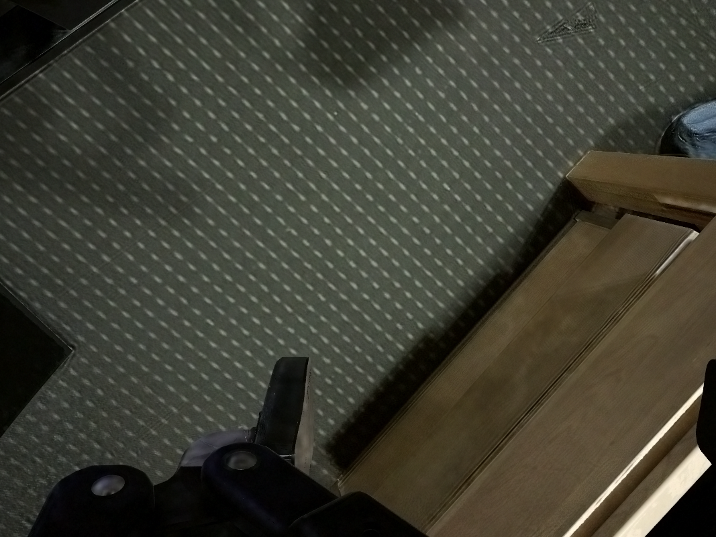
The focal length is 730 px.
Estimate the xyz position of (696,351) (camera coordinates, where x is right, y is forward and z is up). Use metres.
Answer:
(0.284, 0.599, -0.069)

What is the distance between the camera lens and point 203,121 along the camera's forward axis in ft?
3.77

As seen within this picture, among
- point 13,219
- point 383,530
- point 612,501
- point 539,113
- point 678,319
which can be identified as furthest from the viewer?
point 539,113

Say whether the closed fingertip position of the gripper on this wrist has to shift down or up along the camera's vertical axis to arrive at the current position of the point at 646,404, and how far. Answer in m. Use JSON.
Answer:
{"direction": "down", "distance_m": 0.092}

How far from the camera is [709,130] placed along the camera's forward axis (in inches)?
47.60

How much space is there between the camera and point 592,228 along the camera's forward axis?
1164mm

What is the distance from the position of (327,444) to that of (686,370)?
79.0cm

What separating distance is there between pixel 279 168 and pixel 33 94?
0.38 meters

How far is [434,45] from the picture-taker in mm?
1176

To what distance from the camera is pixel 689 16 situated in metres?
1.23

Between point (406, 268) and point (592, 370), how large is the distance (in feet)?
1.87

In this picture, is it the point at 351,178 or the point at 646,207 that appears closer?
the point at 646,207

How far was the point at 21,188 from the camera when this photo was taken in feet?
3.71

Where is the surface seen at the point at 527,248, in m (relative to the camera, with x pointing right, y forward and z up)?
(0.297, 1.262, 0.035)

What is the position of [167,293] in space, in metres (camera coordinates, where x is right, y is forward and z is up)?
(-0.310, 1.190, -0.041)

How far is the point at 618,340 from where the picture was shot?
696mm

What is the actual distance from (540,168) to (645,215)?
19.3cm

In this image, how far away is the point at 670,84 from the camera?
1244 millimetres

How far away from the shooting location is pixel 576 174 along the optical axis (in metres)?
1.22

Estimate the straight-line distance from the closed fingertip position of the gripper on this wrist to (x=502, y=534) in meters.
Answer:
0.52

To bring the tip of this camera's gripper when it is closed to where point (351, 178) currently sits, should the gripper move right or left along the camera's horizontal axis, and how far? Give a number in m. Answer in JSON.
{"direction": "left", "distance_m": 0.043}

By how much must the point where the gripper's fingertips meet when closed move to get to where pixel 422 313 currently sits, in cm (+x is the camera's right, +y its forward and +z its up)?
(7.9, 108.7, -5.4)

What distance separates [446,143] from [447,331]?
327 millimetres

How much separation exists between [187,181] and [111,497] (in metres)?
1.10

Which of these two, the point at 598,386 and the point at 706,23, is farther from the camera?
the point at 706,23

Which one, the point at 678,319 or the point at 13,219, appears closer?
the point at 678,319

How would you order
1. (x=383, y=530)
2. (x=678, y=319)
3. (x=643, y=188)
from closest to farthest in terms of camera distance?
(x=383, y=530), (x=678, y=319), (x=643, y=188)
